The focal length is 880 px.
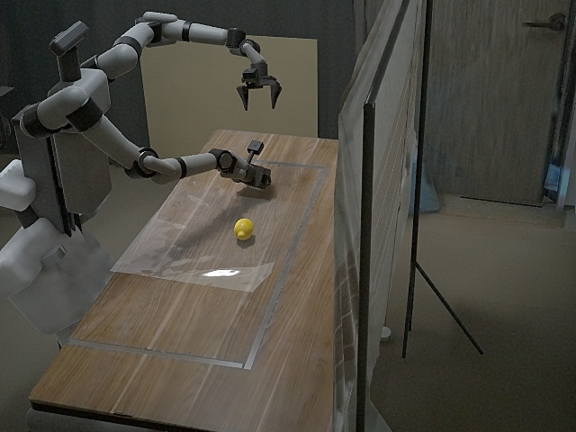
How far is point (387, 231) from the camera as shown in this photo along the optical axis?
8.484ft

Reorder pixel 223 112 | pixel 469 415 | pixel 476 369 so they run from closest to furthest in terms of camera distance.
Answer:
pixel 469 415, pixel 476 369, pixel 223 112

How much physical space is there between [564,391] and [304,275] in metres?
1.381

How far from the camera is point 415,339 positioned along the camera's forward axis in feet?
11.752

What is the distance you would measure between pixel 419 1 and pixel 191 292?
126.2 centimetres

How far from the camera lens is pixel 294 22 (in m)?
4.231

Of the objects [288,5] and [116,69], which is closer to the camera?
[116,69]

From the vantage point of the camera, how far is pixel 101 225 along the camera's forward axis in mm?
4384

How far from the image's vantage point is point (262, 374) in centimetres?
213.6

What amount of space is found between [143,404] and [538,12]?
109.64 inches

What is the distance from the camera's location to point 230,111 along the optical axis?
14.843ft

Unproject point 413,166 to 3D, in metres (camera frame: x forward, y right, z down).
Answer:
(4.143, 0.591, -0.235)

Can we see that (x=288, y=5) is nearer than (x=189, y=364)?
No

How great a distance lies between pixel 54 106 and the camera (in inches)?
92.23

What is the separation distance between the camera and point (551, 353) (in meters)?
3.493

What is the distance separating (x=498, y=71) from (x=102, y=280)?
2.255 m

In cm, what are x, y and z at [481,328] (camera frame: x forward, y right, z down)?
(363.1, 80.0, 46.6)
